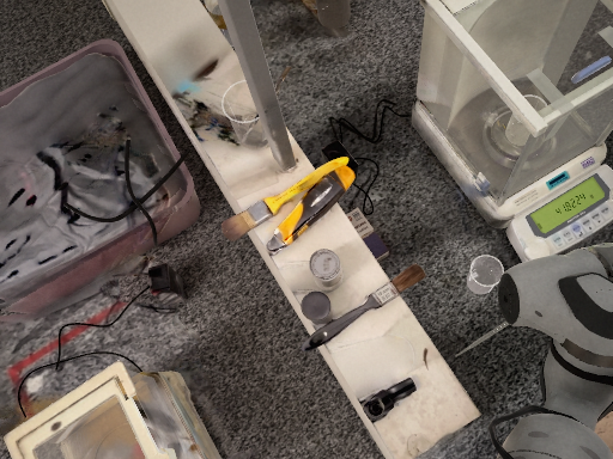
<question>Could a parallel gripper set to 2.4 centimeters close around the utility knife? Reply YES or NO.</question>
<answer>NO</answer>
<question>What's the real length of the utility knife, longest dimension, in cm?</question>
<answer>Roughly 16.0 centimeters at its longest.</answer>
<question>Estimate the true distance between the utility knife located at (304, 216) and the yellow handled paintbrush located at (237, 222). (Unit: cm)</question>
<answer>Somewhere around 9.6 centimeters.</answer>
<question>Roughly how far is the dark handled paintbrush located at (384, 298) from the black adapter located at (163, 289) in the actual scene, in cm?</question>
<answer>Just about 39.3 centimeters.</answer>
